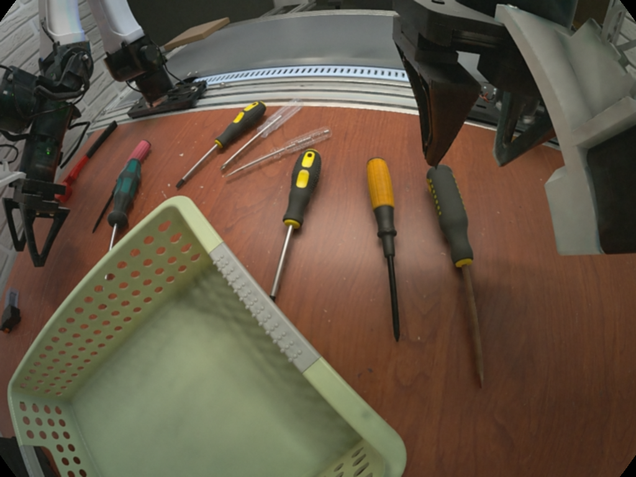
Please compute the straight-line distance between the clear handled screwdriver at (292, 106) and the light green bin at (219, 336).
279 millimeters
How much distance separates the camera from the clear handled screwdriver at (292, 106)?
311 millimeters
Estimate depth: the yellow screwdriver at (382, 199).
217 millimeters
How much further away from here is the dark grey screwdriver at (445, 191) than the spot at (594, 137)?
166 millimeters
Find the distance between the light green bin at (219, 336) and the camera.
193 millimeters
